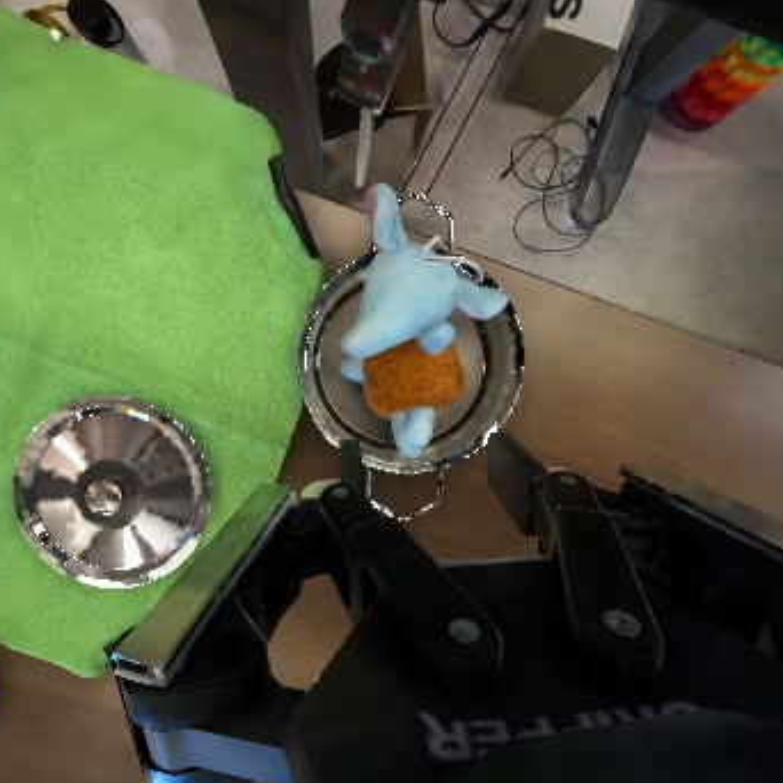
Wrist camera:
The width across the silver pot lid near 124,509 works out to 3.9 inches.
